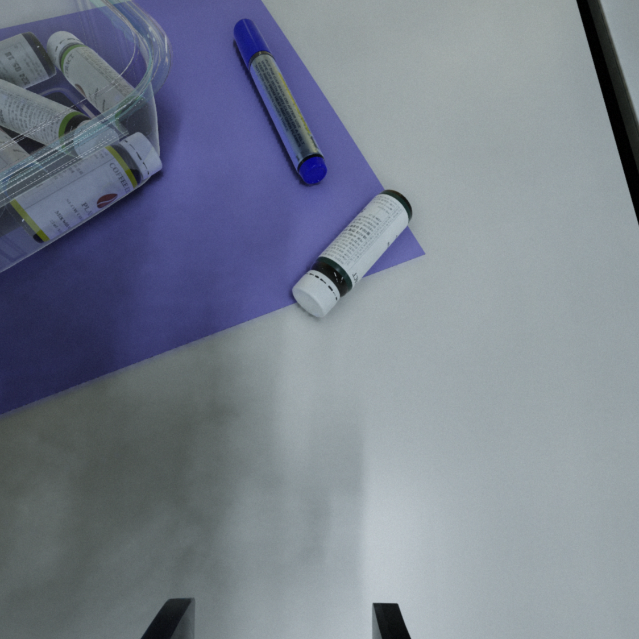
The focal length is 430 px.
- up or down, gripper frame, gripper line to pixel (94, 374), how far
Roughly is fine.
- 7 cm up
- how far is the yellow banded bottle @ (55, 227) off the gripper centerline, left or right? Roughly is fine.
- 12 cm left
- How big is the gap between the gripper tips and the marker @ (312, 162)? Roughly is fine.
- 22 cm
